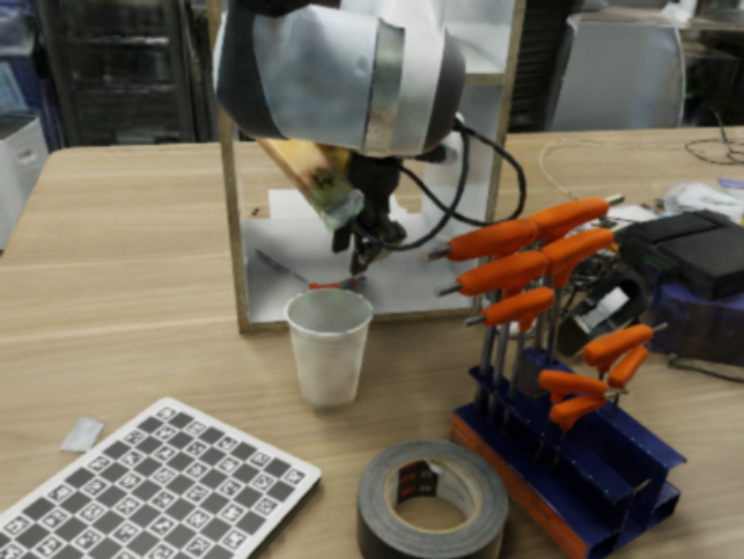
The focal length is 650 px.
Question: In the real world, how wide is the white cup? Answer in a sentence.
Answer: The real-world width of the white cup is close to 7.1 cm.

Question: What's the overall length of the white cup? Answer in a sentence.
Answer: A ruler laid along the white cup would read about 13.0 cm.

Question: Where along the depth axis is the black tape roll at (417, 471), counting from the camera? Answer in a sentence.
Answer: In camera coordinates, the black tape roll at (417, 471) has a depth of 58.6 cm.

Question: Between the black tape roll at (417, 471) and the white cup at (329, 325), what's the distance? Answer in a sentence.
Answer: Measured in 3D, the distance from the black tape roll at (417, 471) to the white cup at (329, 325) is 20.7 cm.

